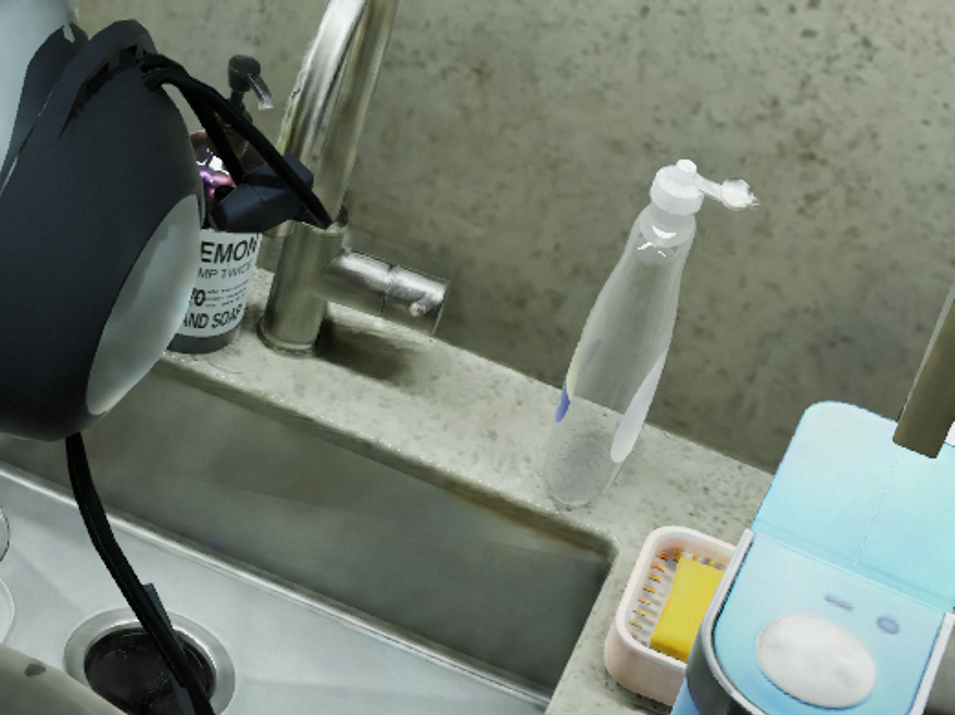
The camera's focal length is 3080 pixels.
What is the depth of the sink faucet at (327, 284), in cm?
208.0
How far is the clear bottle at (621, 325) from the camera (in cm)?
198.3
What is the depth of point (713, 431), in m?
2.07
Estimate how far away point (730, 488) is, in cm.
205.8
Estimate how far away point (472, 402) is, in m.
2.07
